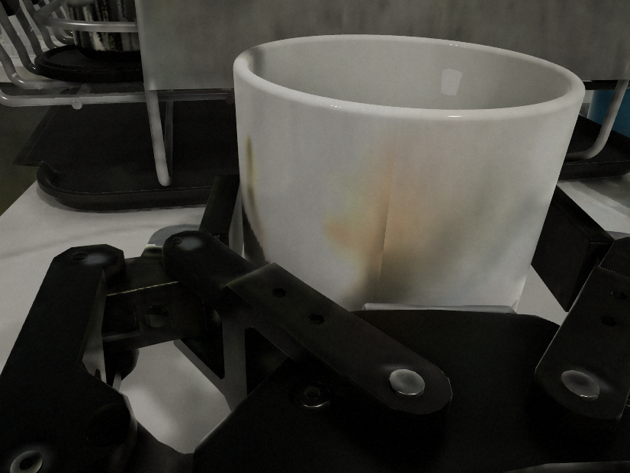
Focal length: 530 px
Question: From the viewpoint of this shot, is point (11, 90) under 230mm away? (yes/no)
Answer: no

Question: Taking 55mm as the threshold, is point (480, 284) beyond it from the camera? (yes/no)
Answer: yes

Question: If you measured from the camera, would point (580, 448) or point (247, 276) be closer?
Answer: Looks like point (580, 448).

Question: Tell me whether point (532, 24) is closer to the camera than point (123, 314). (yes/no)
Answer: no

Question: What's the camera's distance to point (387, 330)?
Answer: Point (387, 330) sits about 96mm away.

